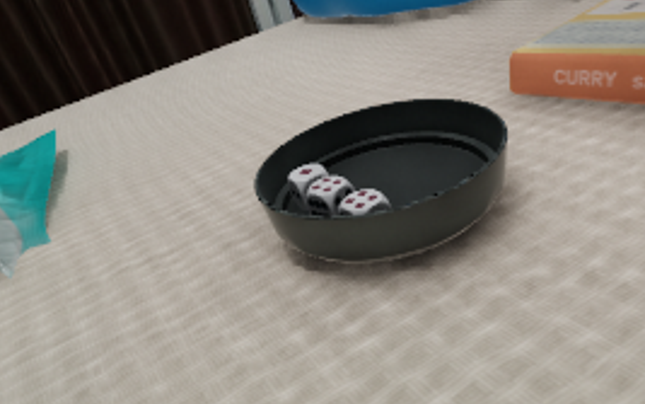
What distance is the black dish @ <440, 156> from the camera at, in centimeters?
18.0 centimetres
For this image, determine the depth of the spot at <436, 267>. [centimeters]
13.2 centimetres
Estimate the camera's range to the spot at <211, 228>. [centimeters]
18.9 centimetres
